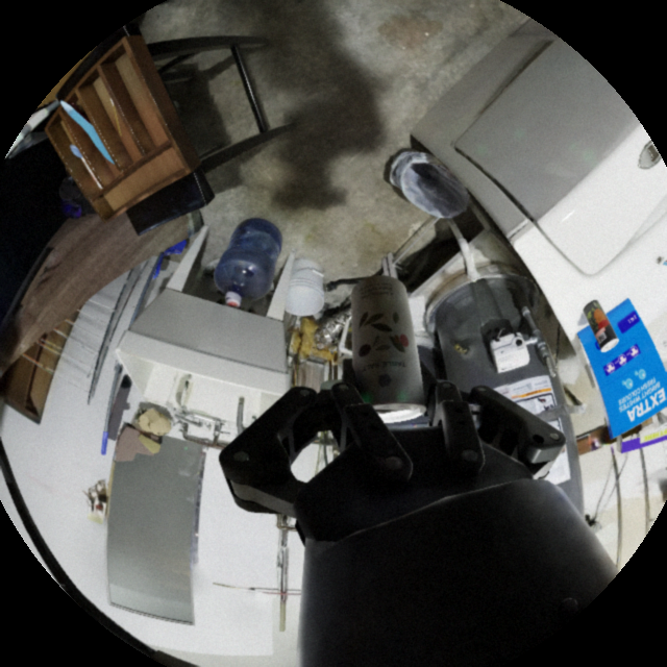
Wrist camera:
- How far are the blue water jug near [262, 249] and pixel [180, 155] from each other? In inches, please. Return JSON.
- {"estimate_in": 30.3}
- Which lies at the greater depth: the blue water jug near [262, 249] or the brown wooden tray near [152, 147]? Return JSON.
- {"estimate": "blue water jug"}
- am i right that pixel [107, 452] is further from camera than the blue plastic knife near [105, 153]
Return JSON.
- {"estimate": true}
- I'd like to know the distance between the brown wooden tray near [152, 147] and the blue plastic knife near [105, 153]. In inches, please. Return JSON.
- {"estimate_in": 4.8}
- Distance between the black wooden stool near [159, 204] and pixel [205, 424] please
In inches, please. Return JSON.
- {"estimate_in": 39.4}
